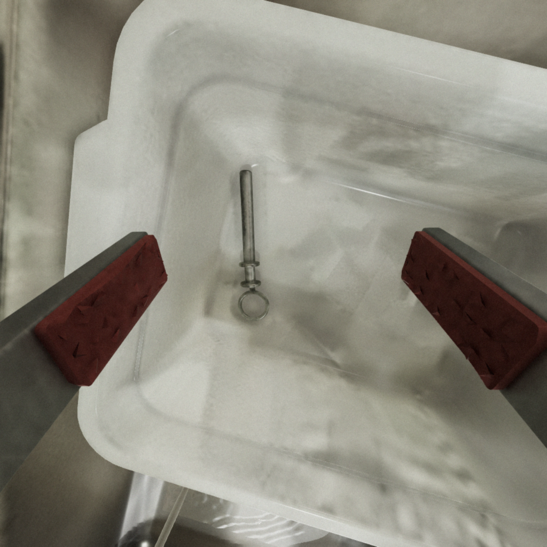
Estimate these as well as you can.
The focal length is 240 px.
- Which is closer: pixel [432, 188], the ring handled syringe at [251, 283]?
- pixel [432, 188]
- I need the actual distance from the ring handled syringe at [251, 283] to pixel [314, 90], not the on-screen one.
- around 139 mm
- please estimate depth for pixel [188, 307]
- around 181 mm
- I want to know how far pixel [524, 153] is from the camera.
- around 100 mm
